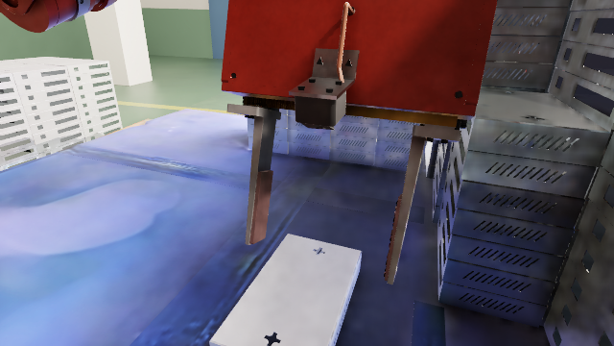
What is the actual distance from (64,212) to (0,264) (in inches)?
4.55

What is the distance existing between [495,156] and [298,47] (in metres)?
0.189

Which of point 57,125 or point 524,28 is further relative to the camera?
point 57,125

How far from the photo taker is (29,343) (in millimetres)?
297

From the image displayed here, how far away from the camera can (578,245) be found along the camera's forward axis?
28.1 cm

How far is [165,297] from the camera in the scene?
13.81 inches

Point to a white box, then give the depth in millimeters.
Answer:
(315, 305), 310 millimeters

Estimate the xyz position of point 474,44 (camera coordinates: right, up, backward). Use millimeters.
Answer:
(88, 68, -178)

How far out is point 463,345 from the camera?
0.308 meters

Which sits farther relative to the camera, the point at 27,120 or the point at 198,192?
the point at 27,120

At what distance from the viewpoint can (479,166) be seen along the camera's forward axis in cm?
29.0

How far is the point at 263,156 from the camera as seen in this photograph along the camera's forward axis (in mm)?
246

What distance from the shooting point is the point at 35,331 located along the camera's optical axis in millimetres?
309

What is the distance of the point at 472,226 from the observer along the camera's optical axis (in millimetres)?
311

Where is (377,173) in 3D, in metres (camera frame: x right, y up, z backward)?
(0.137, -0.001, -0.656)

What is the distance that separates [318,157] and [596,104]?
1.511 feet

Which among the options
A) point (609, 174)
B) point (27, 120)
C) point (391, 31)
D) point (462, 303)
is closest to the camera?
point (391, 31)
